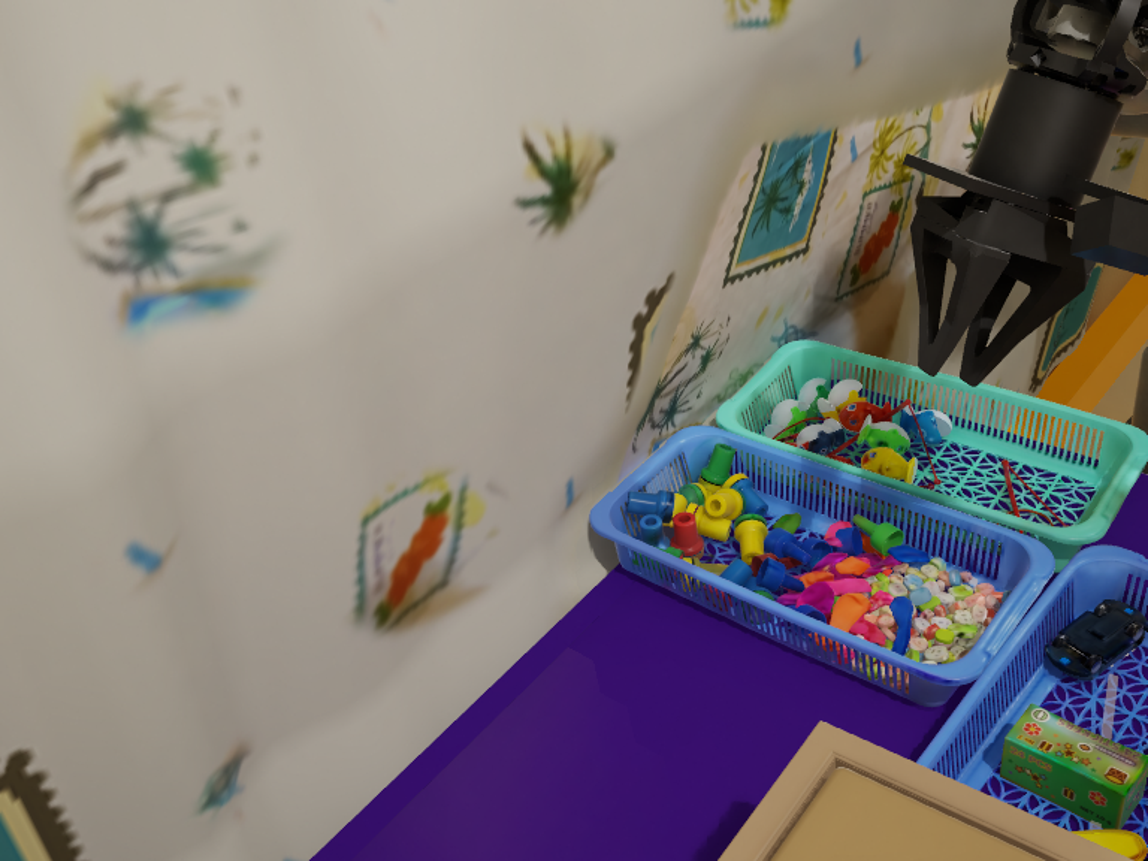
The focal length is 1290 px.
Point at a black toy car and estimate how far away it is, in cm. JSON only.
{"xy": [1100, 627], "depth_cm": 76.7}
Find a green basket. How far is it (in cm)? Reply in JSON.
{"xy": [1106, 504], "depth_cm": 81.4}
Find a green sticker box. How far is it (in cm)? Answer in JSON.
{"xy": [1088, 763], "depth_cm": 67.0}
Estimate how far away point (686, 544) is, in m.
0.873
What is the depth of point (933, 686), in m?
0.740
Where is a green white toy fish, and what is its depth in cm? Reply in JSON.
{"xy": [885, 437], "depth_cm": 93.2}
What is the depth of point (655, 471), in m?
0.905
